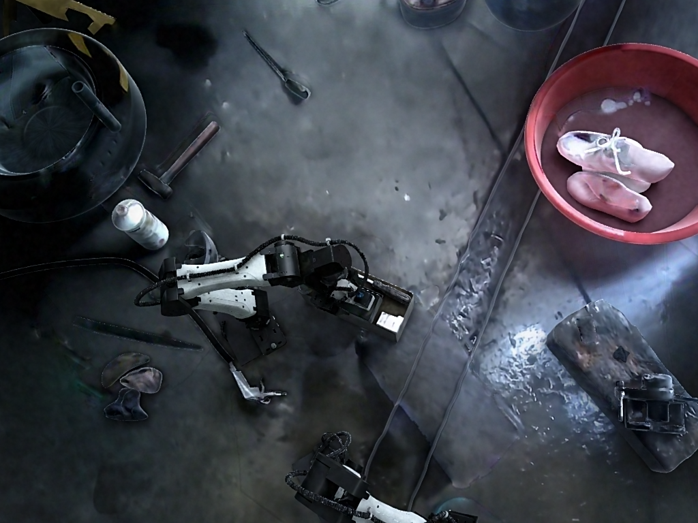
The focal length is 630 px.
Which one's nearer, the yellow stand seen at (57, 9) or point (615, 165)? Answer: point (615, 165)
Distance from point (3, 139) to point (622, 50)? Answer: 1.74 m
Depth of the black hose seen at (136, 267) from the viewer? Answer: 1.73 m
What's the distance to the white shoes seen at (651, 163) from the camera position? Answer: 1.54 m
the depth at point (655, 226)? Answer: 1.58 m
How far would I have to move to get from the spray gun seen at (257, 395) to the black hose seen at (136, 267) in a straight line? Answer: 0.50 m
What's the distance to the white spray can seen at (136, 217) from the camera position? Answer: 1.59 m
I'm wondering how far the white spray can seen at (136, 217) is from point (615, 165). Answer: 1.20 m
